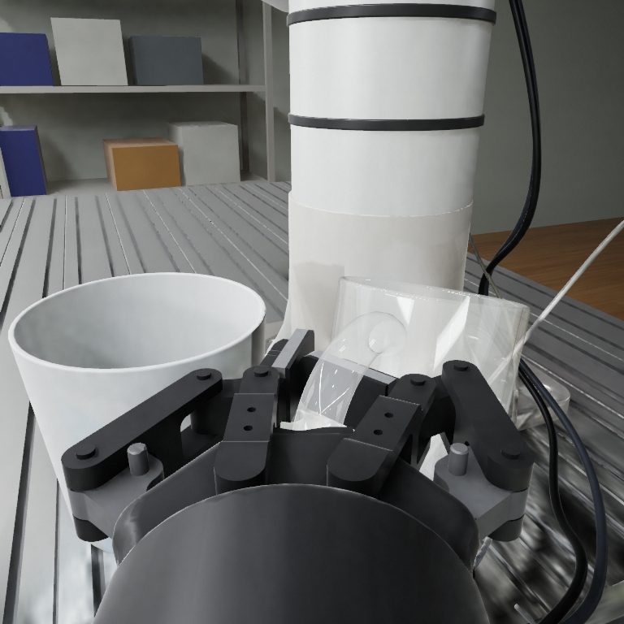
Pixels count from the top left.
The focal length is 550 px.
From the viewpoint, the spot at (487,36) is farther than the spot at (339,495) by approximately 9.6 in.
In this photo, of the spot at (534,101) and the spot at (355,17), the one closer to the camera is the spot at (355,17).
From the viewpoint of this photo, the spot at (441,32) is 12.2 in away.
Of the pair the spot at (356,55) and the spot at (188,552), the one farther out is the spot at (356,55).
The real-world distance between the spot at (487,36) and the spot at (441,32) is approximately 1.8 in.
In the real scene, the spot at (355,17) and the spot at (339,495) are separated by 11.4 in, point to point.
